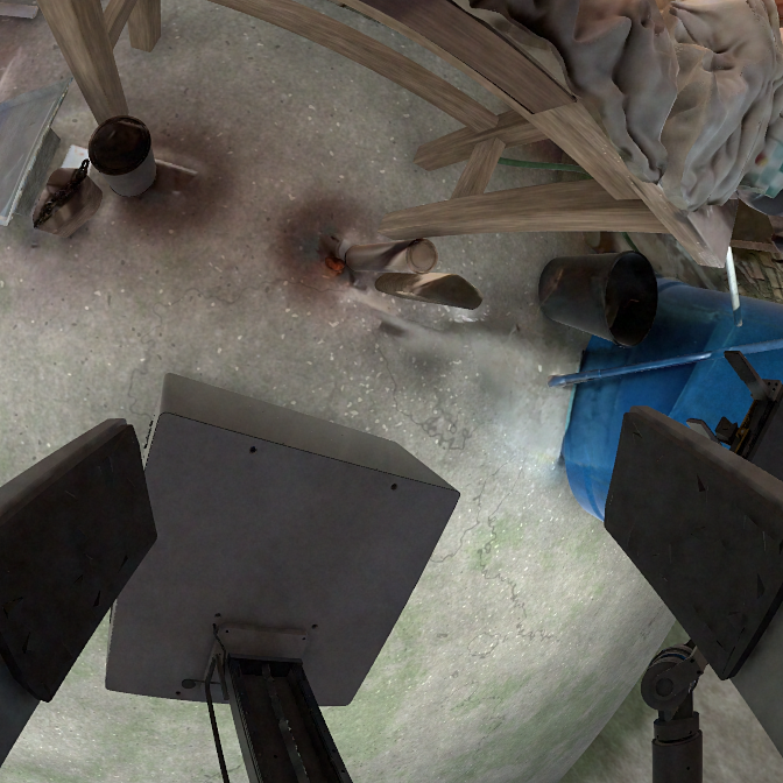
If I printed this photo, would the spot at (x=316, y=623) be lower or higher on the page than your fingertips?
The spot at (x=316, y=623) is lower in the photo.

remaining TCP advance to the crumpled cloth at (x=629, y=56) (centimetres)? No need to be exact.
Along where the gripper points, the separation between its tips and the crumpled cloth at (x=629, y=56) is 19 centimetres.

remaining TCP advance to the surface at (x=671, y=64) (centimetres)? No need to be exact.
Along where the gripper points, the separation between its tips and the surface at (x=671, y=64) is 21 centimetres.

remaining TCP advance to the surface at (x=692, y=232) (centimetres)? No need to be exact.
Along where the gripper points, the separation between its tips and the surface at (x=692, y=232) is 28 centimetres.

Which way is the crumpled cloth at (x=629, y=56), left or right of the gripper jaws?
Relative to my fingers, the crumpled cloth at (x=629, y=56) is on my right.

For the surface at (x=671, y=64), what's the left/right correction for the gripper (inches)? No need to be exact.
I need to move sideways to line up with the surface at (x=671, y=64), and the move is 9 inches right.

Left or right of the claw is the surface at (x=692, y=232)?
In this image, the surface at (x=692, y=232) sits on the gripper's right.

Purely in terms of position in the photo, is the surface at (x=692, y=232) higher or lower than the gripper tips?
In the photo, the surface at (x=692, y=232) appears higher than the gripper tips.

